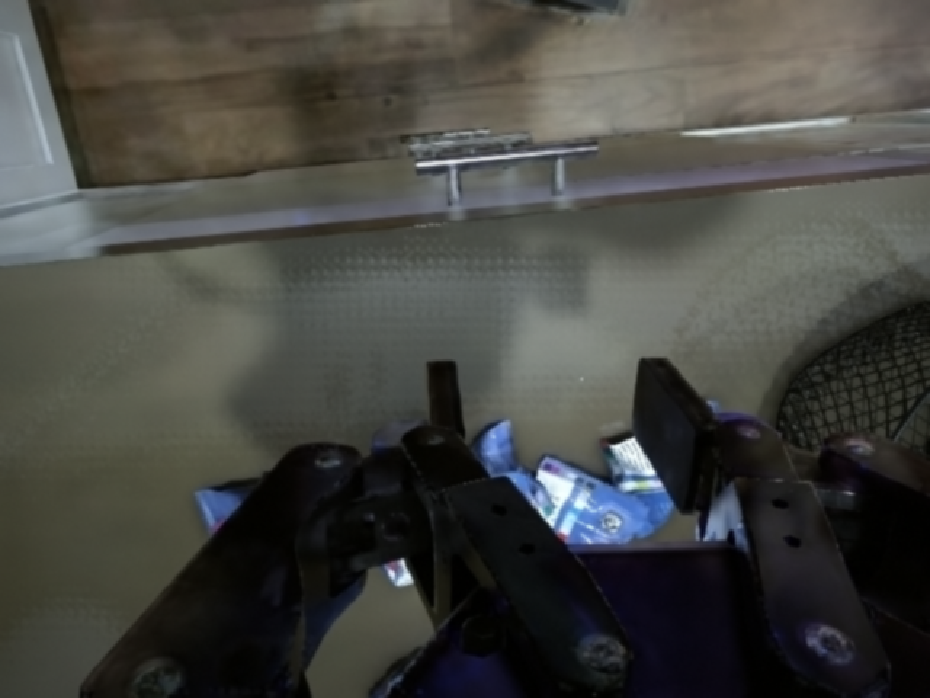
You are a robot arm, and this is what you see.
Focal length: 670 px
Looking at this photo, what's the depth of the black mesh basket seen at [908, 418]? I need it in centimetres.
=> 29.2
Compute the lateral displacement of the black mesh basket seen at [908, 418] from the center of the fingertips. I need it in centimetres.
=> 18.0 to the right
Could you estimate how far pixel [568, 402] is from the fingertips of the gripper? I need it in centimetres.
=> 22.3
how much do we shift the wrist sideways to center the fingers on pixel [288, 380]
I need it in centimetres.
=> 10.7 to the left
In the camera on the hand, the black mesh basket seen at [908, 418] is how much up or down from the gripper center line? I need it in centimetres.
=> 6.3 down
